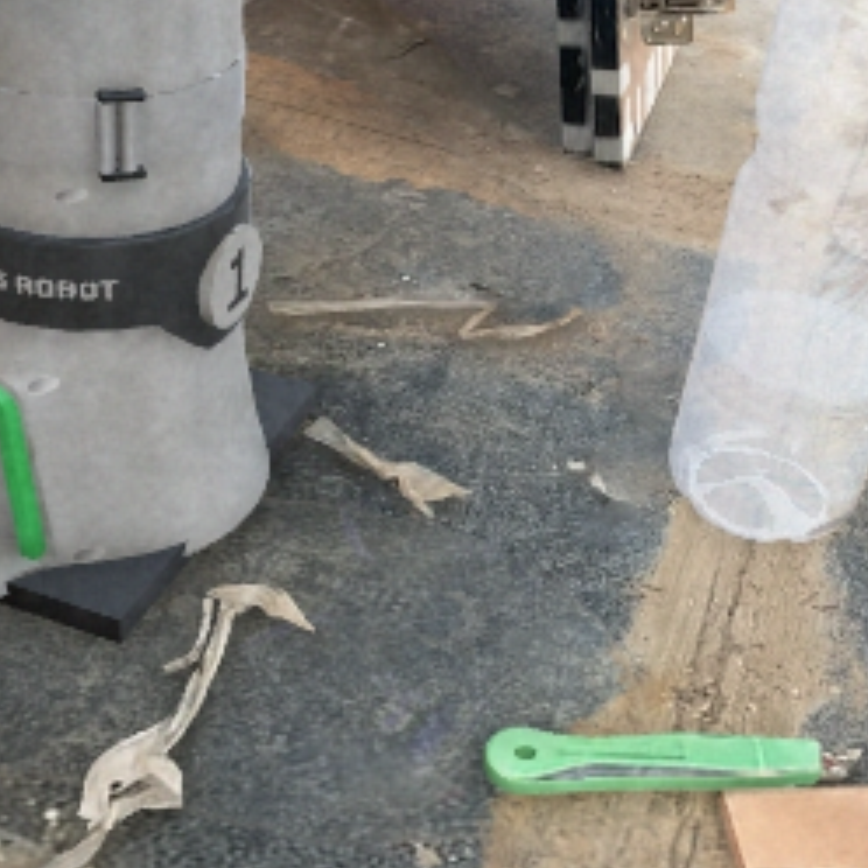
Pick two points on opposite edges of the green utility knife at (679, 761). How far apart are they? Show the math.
True size ≈ 14.3 cm
Edges: (483, 761), (857, 761)
Size in pixels = 857 − 483 = 374 px
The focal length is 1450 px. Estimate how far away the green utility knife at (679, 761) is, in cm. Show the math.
Distance from the camera = focal length × true size ÷ size in pixels = 1450 × 14.3 ÷ 374 = 55.4 cm
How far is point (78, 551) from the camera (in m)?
0.552
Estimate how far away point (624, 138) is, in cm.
94.7
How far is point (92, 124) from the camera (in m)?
0.469
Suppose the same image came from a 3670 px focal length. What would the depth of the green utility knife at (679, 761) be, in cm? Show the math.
Distance from the camera = focal length × true size ÷ size in pixels = 3670 × 14.3 ÷ 374 = 140.3 cm
